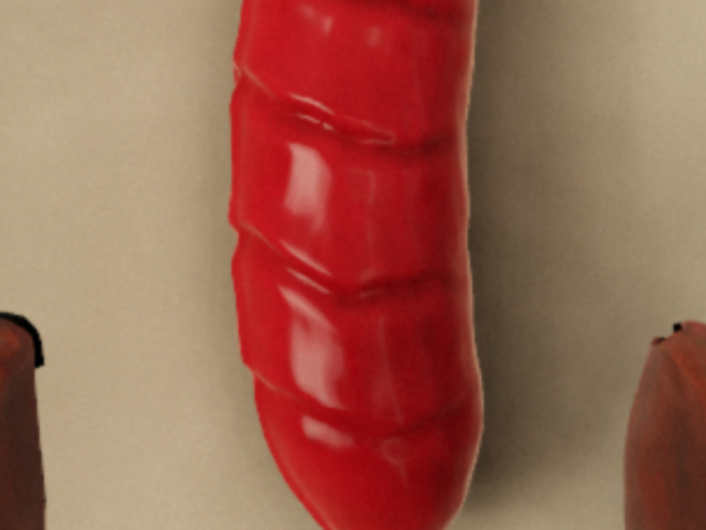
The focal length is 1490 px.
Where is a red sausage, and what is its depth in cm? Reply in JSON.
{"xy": [364, 165], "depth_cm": 16.3}
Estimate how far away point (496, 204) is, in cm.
19.1
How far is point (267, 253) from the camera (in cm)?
16.7
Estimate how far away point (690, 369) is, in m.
0.112
